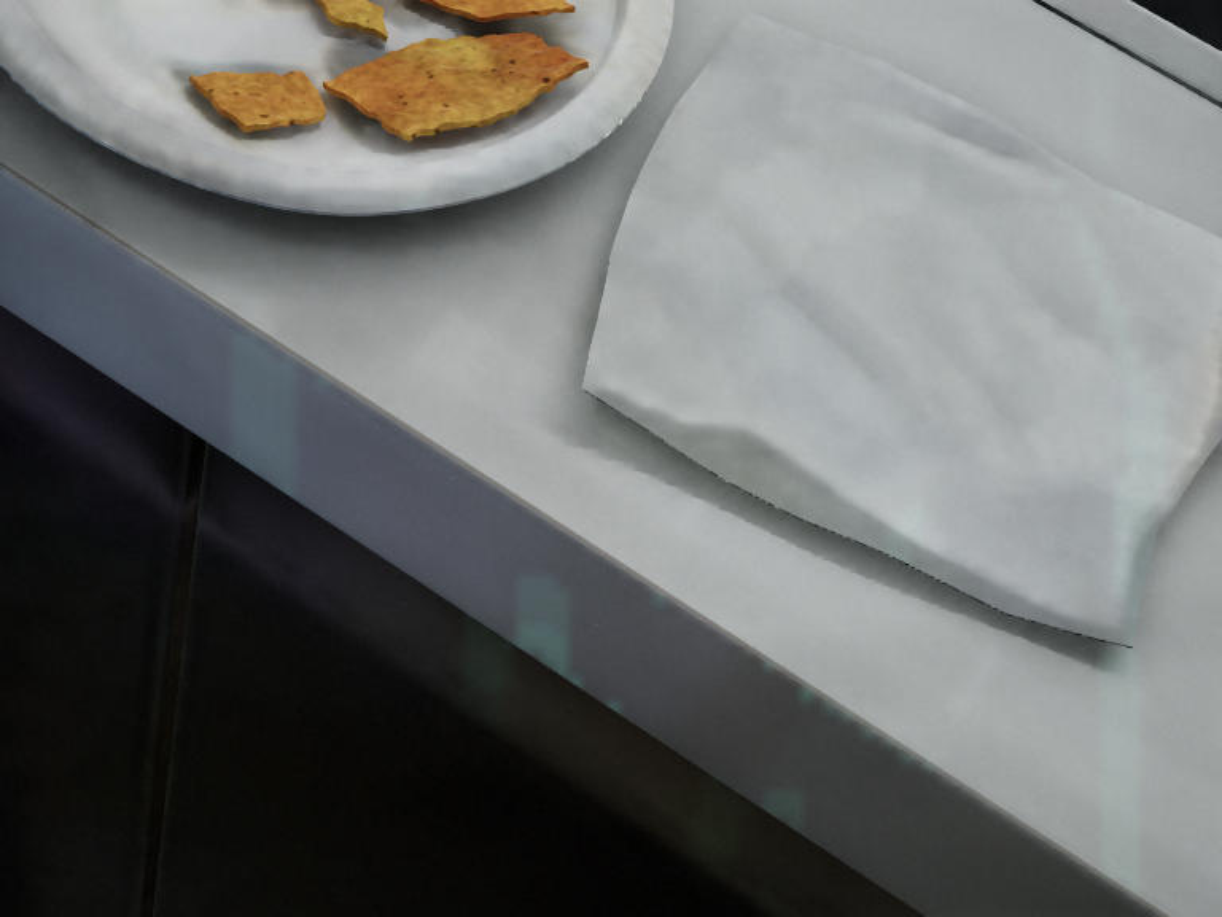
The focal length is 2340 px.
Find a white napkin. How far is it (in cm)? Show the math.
Location: (920, 276)
Edge pixels: (630, 194), (1207, 458)
Size in pixels = sqrt((1207 - 630)^2 + (458 - 194)^2) = 635 px
Real size: about 12.7 cm
Distance from the camera = focal length * real size / size in pixels = 2340 * 12.7 / 635 = 46.8 cm
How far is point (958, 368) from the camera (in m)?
0.465
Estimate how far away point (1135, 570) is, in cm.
44.2
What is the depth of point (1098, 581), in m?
0.439
